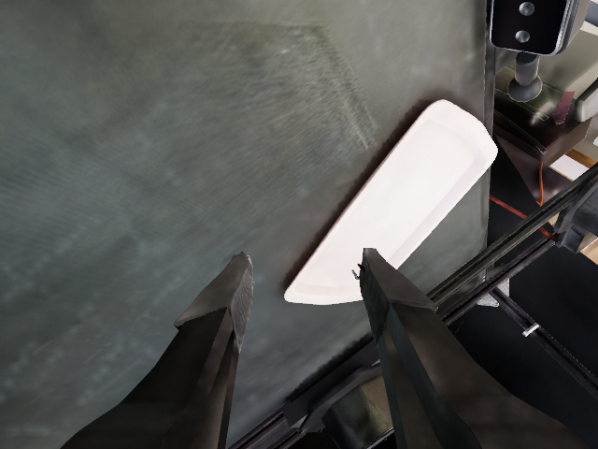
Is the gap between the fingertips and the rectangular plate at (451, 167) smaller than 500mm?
yes
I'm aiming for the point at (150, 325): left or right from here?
left
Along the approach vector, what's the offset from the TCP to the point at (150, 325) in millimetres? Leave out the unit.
74
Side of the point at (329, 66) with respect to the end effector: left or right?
right
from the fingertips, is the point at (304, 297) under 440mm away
yes
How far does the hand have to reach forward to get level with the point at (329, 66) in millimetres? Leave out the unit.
124
